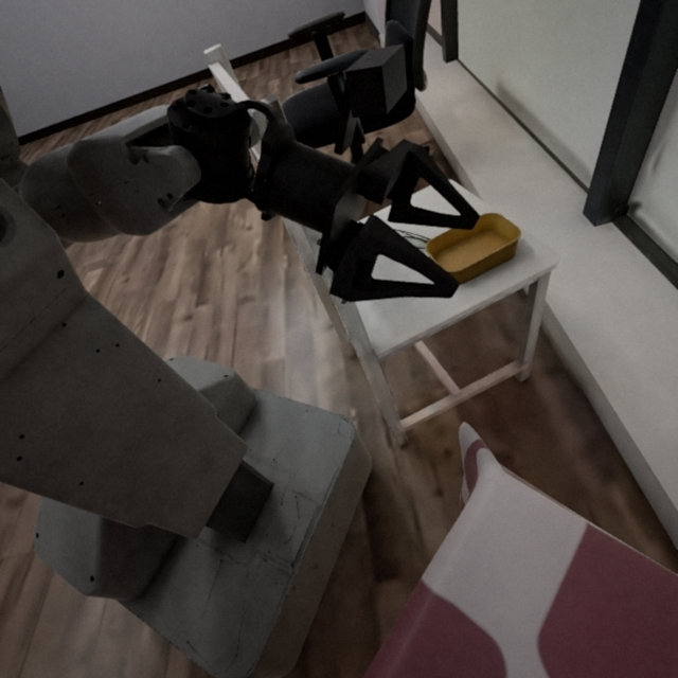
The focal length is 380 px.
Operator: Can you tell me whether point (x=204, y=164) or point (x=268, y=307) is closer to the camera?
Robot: Point (x=204, y=164) sits closer.
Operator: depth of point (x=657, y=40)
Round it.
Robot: 84 centimeters, roughly.
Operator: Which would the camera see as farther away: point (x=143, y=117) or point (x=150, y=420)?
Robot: Point (x=150, y=420) is the farther one.
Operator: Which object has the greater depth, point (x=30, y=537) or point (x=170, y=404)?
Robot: Point (x=30, y=537).
